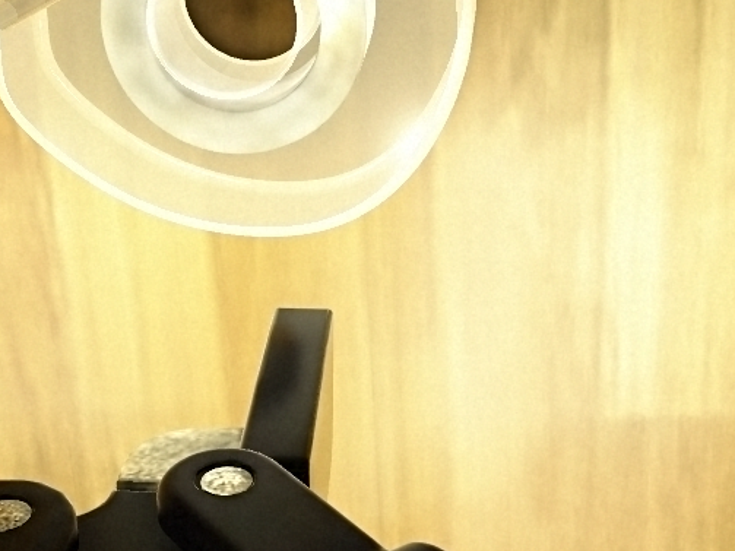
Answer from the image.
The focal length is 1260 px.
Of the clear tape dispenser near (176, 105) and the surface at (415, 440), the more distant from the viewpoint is the surface at (415, 440).
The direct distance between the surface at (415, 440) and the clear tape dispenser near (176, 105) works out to 8.1 centimeters.
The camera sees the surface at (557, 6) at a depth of 19.8 centimeters.
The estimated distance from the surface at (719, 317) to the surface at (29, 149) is 12.2 centimeters.
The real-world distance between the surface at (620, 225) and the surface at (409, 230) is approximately 3.5 centimeters.
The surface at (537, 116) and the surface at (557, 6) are 1.8 centimeters apart.
